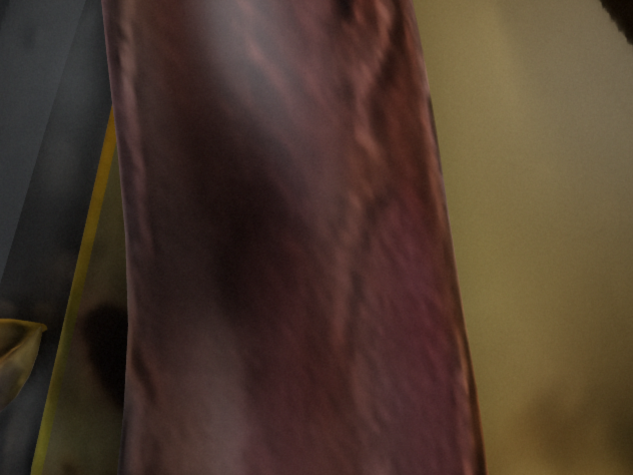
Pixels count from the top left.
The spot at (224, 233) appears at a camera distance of 0.081 m.
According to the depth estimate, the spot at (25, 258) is 0.163 m from the camera.
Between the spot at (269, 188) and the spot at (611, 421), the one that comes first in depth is the spot at (269, 188).
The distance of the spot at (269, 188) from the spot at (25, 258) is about 0.102 m.
